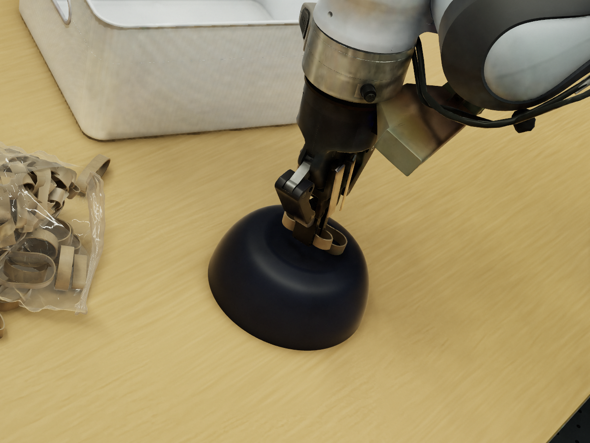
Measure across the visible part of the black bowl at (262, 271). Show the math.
Actual span: about 16.3 cm
Edge pixels: (210, 257), (368, 298)
Apparent span = sqrt((368 - 210)^2 + (298 - 257)^2) = 163 px
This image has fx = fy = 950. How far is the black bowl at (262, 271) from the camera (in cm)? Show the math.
Distance = focal length * actual span / apparent span = 950 * 16.3 / 163 = 95.0 cm
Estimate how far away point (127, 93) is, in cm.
103.0
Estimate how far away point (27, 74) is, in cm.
111.7
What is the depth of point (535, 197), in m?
1.25
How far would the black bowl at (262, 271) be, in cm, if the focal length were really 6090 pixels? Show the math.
Distance = focal length * actual span / apparent span = 6090 * 16.3 / 163 = 609.0 cm
